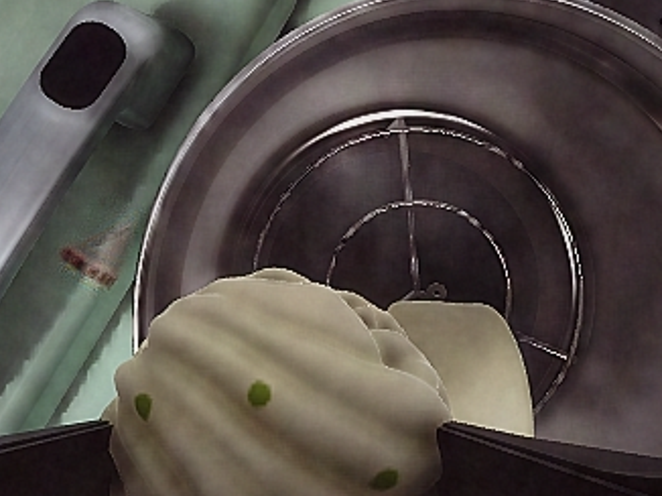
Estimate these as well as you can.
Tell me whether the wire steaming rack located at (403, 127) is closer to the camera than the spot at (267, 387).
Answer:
No.
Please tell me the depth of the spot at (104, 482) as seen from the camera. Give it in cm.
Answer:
8.0 centimeters.
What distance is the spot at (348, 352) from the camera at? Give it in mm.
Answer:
80 millimeters.
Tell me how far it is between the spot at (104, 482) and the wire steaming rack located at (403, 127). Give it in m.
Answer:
0.139 meters.
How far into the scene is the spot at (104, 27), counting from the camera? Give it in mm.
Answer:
140 millimeters.
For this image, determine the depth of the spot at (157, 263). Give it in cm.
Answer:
13.6 centimeters.
